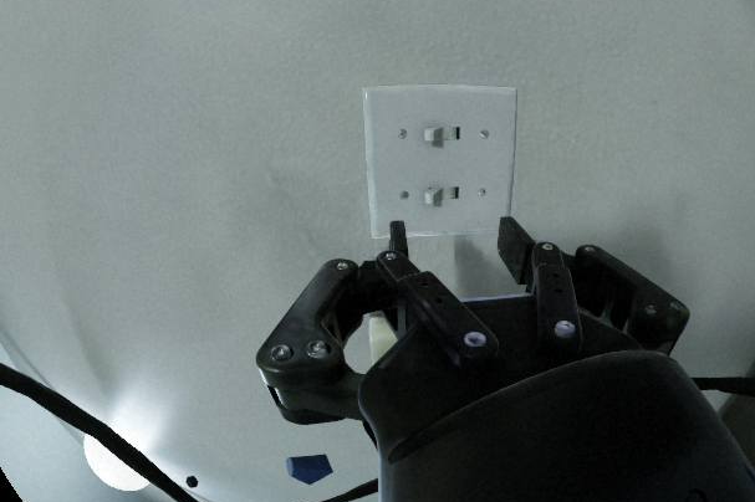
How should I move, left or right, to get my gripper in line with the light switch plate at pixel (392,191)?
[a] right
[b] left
[b] left
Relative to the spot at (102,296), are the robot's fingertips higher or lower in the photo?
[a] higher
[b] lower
[a] higher
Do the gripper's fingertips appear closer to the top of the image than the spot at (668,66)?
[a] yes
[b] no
[b] no
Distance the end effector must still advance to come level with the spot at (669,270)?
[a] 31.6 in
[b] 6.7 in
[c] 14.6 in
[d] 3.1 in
[d] 3.1 in
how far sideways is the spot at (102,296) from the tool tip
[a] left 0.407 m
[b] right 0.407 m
[a] left 0.407 m
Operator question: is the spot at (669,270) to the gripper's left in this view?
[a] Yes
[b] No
[b] No
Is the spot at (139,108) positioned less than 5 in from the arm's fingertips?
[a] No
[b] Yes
[a] No
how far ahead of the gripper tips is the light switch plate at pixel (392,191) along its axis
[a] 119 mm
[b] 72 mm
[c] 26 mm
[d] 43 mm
[b] 72 mm
